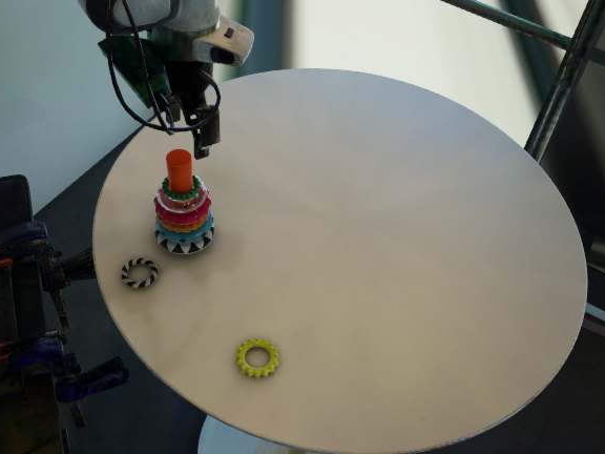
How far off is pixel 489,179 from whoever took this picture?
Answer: ~1.47 m
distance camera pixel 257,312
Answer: ~1.21 m
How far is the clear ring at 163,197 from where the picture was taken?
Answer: ~1.20 m
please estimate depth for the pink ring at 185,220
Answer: ~1.21 m
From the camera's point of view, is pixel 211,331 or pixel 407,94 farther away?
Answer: pixel 407,94
